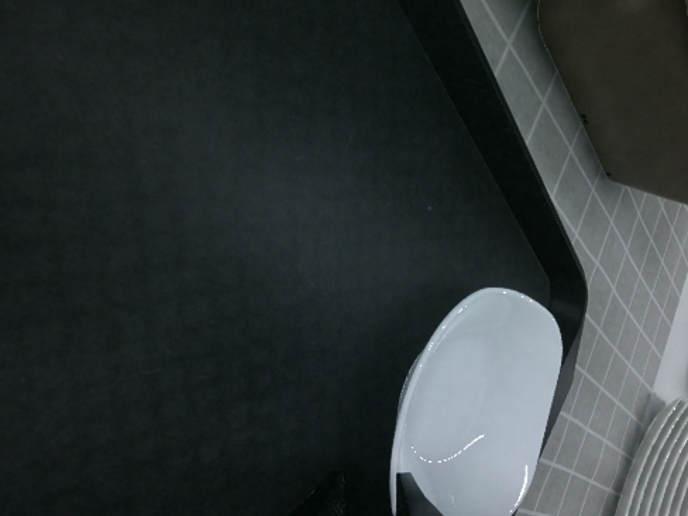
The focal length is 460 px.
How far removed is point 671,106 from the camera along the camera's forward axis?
23.2 cm

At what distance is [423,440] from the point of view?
230 millimetres

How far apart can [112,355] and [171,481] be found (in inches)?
1.93

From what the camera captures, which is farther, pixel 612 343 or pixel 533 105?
pixel 612 343

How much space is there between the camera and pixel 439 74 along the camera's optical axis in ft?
0.68

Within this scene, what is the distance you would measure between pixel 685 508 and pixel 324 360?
417 mm

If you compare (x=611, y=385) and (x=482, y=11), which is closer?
(x=482, y=11)

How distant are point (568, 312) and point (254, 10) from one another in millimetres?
258

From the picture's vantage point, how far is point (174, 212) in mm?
148

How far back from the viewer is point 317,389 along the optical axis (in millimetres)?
190

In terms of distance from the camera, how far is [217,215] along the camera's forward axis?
6.14 inches

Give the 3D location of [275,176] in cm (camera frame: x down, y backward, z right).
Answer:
(-2.9, -16.6, -2.4)

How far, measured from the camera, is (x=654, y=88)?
0.755 ft

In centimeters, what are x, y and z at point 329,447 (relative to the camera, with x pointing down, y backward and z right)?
(8.1, -19.8, -0.6)

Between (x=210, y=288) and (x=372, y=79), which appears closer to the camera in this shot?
(x=210, y=288)

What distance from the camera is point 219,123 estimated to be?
0.15 m

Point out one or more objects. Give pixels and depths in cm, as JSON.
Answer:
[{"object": "white dish", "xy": [467, 403], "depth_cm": 24.8}]

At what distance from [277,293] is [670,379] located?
1.815ft
